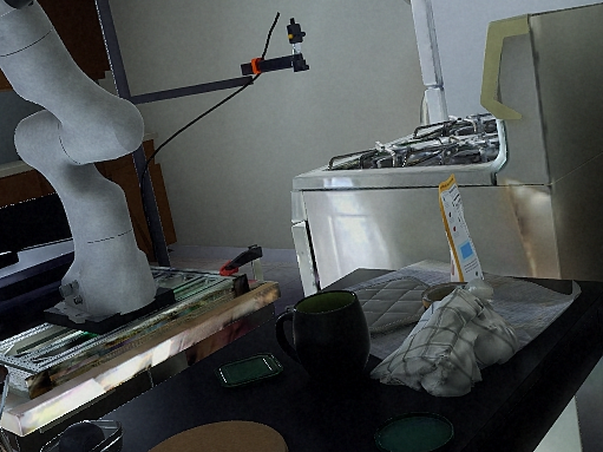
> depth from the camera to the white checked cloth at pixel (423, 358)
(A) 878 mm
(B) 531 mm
A
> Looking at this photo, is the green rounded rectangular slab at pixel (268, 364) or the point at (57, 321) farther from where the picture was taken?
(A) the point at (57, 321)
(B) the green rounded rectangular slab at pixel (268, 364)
A
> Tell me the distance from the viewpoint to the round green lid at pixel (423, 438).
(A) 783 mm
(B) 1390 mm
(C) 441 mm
A
